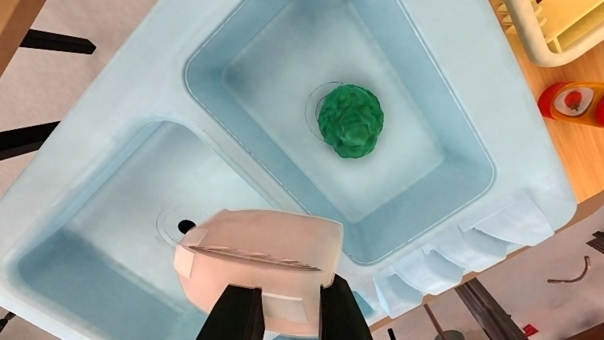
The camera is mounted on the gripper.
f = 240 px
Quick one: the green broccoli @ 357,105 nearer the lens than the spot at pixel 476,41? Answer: No.
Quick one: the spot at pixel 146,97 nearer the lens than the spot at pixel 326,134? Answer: Yes.
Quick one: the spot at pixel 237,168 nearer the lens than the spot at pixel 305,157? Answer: Yes.
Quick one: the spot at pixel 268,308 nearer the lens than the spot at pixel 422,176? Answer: Yes.
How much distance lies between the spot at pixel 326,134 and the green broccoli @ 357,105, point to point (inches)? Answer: 1.2
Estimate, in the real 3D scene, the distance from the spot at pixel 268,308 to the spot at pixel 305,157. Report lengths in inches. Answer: 5.1
